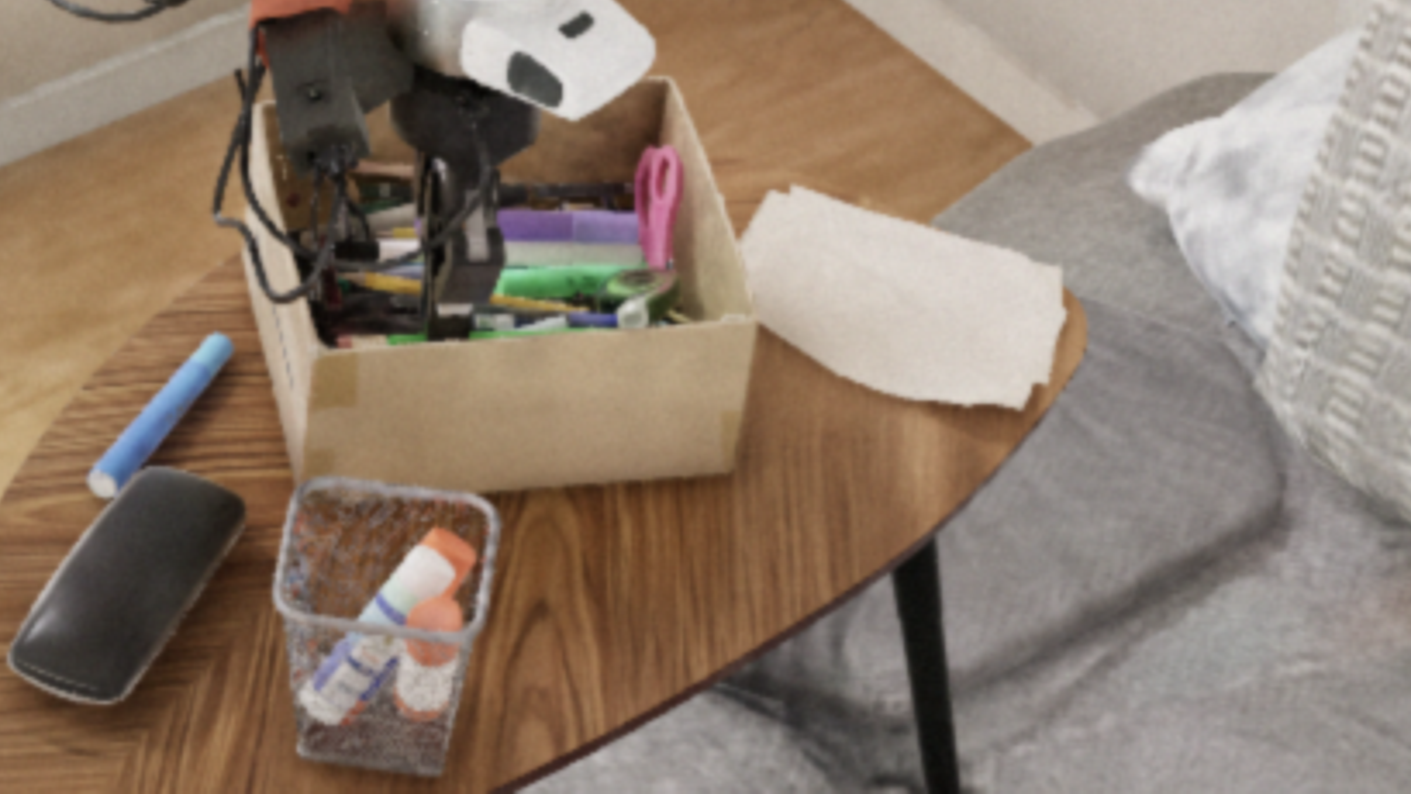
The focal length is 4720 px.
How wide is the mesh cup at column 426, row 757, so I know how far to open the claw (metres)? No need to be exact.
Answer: approx. 0.1 m
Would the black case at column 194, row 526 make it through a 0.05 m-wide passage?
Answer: no
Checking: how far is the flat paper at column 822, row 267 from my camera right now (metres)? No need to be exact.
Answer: approx. 2.6 m
